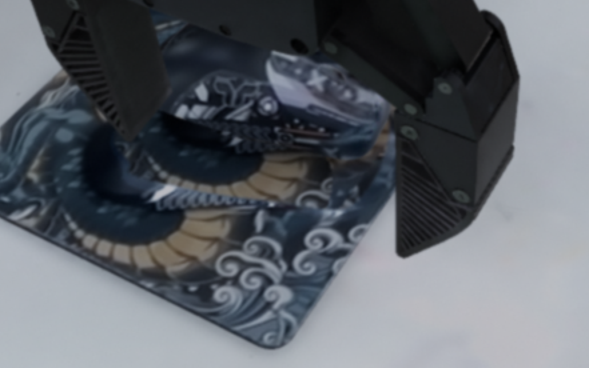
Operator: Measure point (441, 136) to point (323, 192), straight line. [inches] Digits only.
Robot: 8.5
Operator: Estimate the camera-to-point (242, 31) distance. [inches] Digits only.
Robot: 10.9
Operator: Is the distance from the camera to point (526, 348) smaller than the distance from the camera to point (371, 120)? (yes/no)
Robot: Yes.
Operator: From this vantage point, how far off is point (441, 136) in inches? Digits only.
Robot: 11.4
